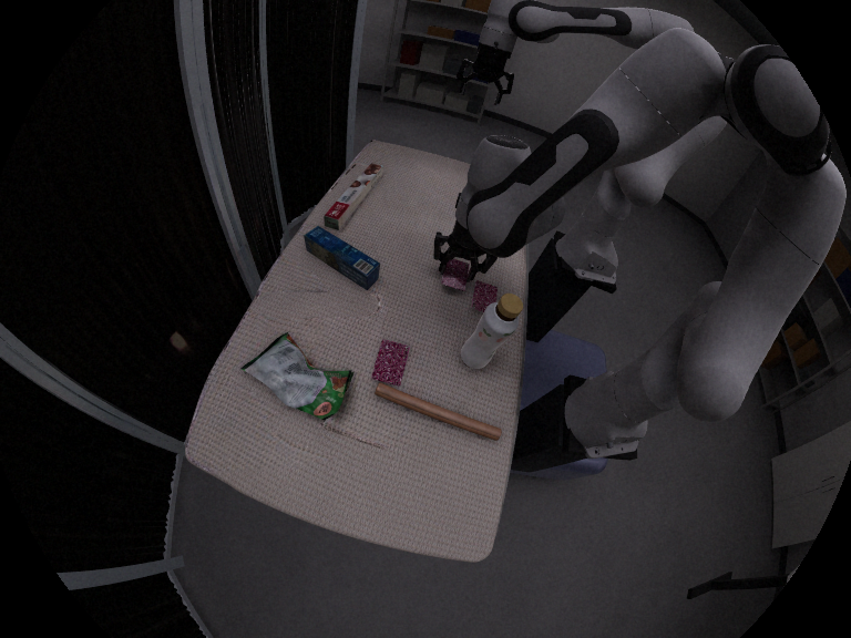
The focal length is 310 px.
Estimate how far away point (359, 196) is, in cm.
80.0
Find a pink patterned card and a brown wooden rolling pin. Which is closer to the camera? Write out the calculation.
Pink patterned card: pixel (450, 279), depth ~ 69.6 cm
Brown wooden rolling pin: pixel (390, 394), depth ~ 52.9 cm
Depths: 52.9 < 69.6
Closer: brown wooden rolling pin
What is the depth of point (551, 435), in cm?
59.6
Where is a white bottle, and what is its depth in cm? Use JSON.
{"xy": [491, 328], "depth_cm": 48.3}
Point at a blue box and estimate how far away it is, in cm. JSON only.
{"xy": [320, 240], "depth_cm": 65.4}
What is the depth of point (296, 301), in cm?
62.1
